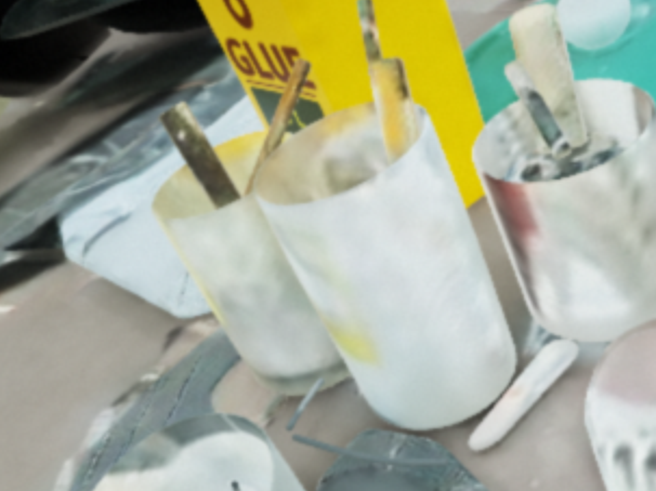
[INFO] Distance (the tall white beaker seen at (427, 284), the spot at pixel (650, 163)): 97 millimeters
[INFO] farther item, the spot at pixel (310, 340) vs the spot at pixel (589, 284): The spot at pixel (310, 340)
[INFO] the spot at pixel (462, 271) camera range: 297 millimeters
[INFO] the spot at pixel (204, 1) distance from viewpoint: 451 millimeters
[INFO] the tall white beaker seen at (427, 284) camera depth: 288 millimeters
